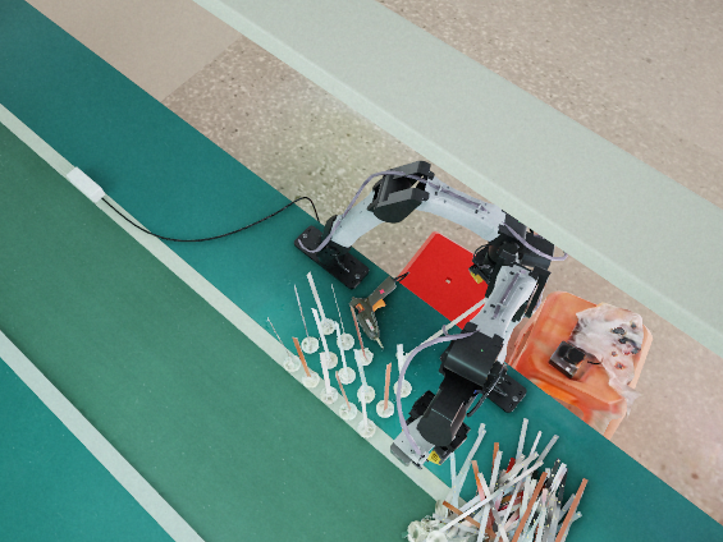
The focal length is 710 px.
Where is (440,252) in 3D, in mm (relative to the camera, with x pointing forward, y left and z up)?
(2063, -230, 54)

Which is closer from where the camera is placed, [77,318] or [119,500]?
[119,500]

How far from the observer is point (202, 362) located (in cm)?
167.4

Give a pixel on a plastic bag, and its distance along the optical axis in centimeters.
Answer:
[600, 329], 187.9 centimeters

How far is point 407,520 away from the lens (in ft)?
4.906

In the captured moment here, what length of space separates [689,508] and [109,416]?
1270mm

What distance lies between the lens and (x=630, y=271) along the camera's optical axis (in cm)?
66.6

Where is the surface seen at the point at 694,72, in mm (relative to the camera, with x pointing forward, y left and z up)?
(2898, -1353, 809)

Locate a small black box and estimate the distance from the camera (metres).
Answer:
(564, 359), 1.858 metres

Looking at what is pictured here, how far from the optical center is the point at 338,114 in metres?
2.885

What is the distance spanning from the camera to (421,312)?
169.5 centimetres

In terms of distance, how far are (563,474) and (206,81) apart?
2.220 metres

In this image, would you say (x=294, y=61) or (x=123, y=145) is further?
(x=123, y=145)

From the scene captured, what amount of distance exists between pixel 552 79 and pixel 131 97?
1709mm

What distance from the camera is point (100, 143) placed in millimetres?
1962

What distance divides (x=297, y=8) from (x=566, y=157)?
1.182 feet

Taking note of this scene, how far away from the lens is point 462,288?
79.10 inches

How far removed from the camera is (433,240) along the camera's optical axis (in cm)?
208.0

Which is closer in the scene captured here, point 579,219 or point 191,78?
point 579,219
